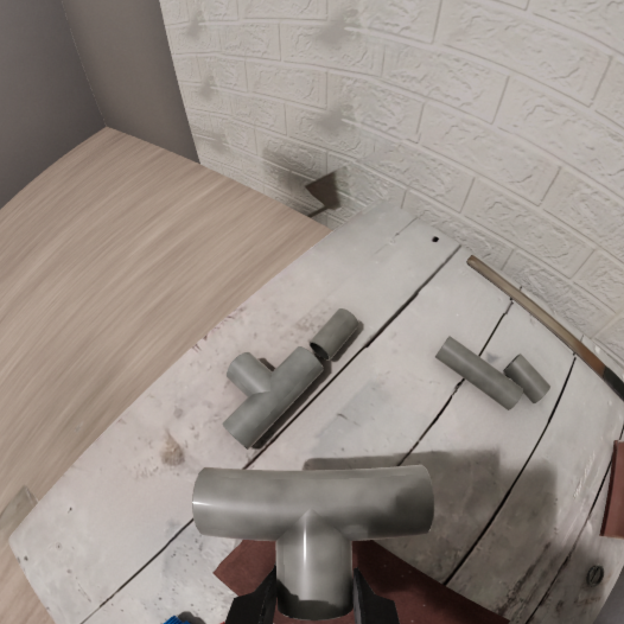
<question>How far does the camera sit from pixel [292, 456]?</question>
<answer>0.226 metres.</answer>
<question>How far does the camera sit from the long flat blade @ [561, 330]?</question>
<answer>0.268 metres.</answer>
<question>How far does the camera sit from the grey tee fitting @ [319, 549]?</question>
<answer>0.102 metres.</answer>
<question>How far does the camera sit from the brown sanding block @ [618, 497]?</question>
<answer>0.170 metres.</answer>
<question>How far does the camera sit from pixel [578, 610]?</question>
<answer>0.129 metres.</answer>
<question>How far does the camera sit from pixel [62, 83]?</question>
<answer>0.866 metres.</answer>
